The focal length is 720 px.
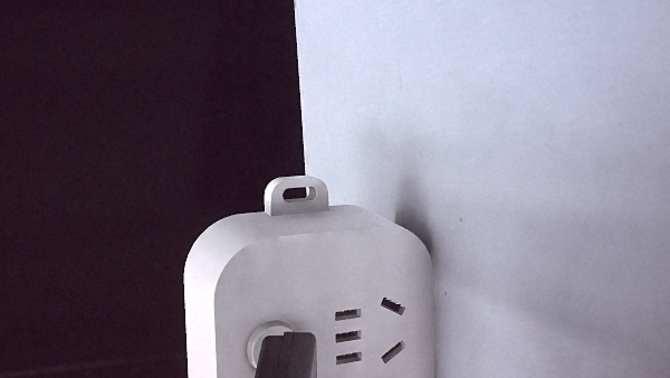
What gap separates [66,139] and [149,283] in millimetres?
284

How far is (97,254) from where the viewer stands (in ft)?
3.953

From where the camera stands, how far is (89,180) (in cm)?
121.5

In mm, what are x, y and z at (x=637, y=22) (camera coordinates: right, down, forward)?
(53, -29, 127)

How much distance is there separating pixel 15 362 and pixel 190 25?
644 mm

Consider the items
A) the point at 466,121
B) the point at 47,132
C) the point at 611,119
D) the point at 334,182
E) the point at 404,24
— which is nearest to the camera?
the point at 611,119

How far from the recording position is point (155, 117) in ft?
4.082

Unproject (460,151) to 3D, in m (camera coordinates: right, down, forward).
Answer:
(0.033, -0.010, 0.192)

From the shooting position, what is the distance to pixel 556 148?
15.3cm

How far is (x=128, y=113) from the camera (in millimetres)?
1235

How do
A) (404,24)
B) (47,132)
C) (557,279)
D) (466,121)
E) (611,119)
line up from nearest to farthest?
(611,119), (557,279), (466,121), (404,24), (47,132)

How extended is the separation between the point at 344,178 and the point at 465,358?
102 millimetres

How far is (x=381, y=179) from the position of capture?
0.810ft

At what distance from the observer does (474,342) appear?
19.5 cm

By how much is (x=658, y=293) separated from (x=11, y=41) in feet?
4.101

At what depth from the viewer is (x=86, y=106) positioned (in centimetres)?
122.0

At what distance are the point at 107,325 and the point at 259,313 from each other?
1.119 m

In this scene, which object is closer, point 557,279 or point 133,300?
point 557,279

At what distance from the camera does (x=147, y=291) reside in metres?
1.251

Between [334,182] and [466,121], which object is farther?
[334,182]

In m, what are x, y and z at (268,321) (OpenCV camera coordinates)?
(-0.018, 0.036, 0.196)

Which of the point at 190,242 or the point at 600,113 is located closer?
the point at 600,113
